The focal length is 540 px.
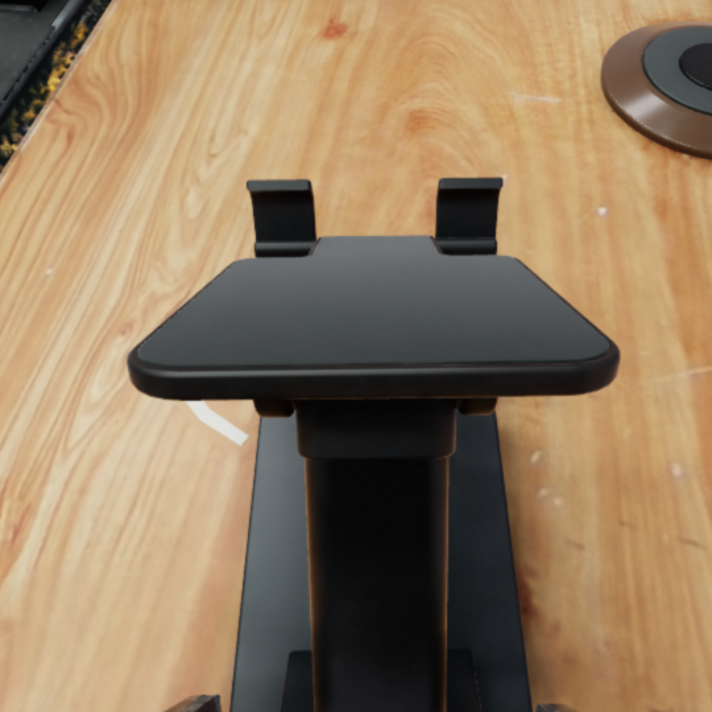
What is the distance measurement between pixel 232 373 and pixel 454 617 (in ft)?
0.32

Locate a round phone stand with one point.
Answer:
(649,69)

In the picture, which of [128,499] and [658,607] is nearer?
[658,607]

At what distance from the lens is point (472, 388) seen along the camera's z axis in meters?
0.06

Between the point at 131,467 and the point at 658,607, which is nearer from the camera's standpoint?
the point at 658,607

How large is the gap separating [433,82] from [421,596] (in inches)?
9.21

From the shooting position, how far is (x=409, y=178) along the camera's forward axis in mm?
221

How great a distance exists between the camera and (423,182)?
219 millimetres

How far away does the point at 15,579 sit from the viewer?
0.477 feet

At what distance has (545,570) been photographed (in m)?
0.14

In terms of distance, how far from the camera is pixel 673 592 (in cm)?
13.4

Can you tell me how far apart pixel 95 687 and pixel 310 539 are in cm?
8.6

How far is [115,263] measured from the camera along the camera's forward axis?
0.20 m

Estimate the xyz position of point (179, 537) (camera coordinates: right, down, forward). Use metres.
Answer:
(-0.048, 0.050, 0.149)

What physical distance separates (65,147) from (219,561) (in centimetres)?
18.9

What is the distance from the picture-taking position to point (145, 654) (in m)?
0.13

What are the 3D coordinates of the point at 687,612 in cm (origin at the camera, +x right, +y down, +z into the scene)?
(8.6, 6.6, 13.2)

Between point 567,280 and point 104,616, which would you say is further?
point 567,280

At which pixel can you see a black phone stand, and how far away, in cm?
(375, 512), 8.7 cm
